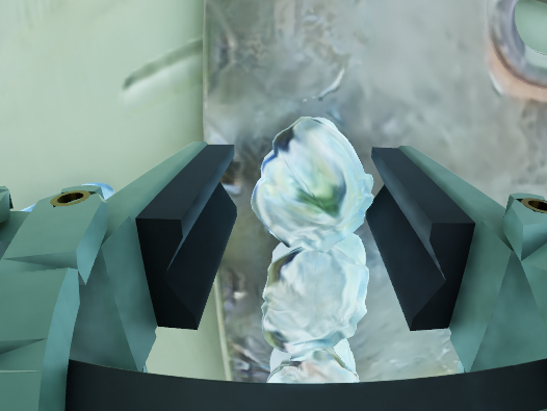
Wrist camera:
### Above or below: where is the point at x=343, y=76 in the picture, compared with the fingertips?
above

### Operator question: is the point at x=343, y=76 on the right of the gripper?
yes

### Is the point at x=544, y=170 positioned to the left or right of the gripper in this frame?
right

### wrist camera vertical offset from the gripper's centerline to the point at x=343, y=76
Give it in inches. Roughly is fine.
1 inch up

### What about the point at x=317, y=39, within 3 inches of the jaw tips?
yes

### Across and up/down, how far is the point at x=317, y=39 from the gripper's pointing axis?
right by 0.2 inches; up by 1.6 inches

